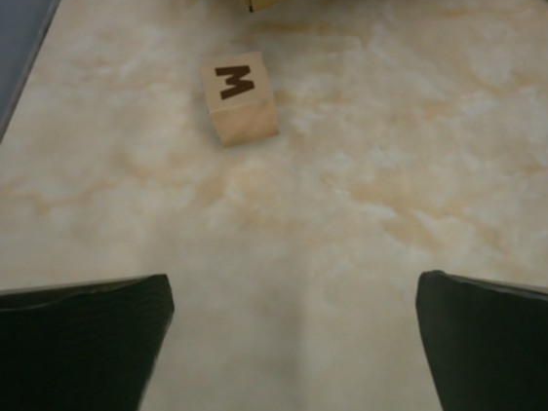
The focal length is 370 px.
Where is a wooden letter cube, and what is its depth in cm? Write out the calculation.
Pixel: (236, 101)
Edges: (230, 56), (249, 142)
Size in pixels = √((249 − 230)² + (142 − 56)²) = 88 px
True size ≈ 4.1 cm
Depth = focal length × true size / size in pixels = 370 × 4.1 / 88 = 17.2 cm
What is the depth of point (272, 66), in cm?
21.3
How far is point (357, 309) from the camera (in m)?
0.16
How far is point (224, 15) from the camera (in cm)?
22.9
